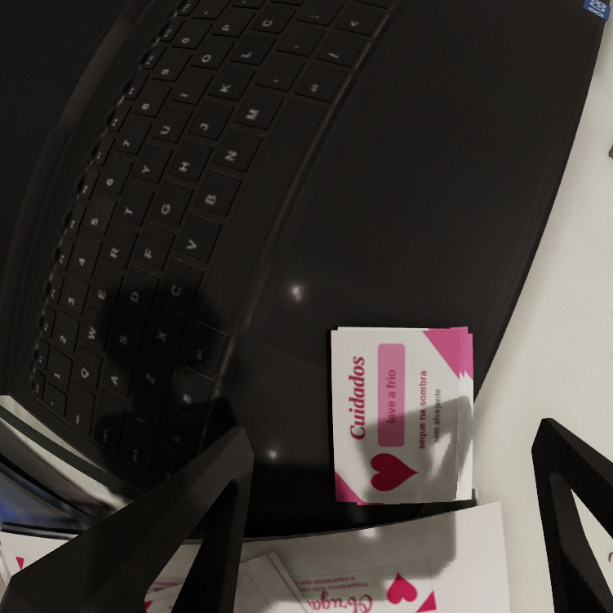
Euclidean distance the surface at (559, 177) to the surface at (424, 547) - 15.4 centimeters
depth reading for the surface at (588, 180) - 12.7 centimeters
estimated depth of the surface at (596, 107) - 12.5 centimeters
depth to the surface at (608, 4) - 11.0 centimeters
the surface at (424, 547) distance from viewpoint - 12.4 centimeters
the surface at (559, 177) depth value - 11.9 centimeters
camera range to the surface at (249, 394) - 14.3 centimeters
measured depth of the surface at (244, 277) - 14.2 centimeters
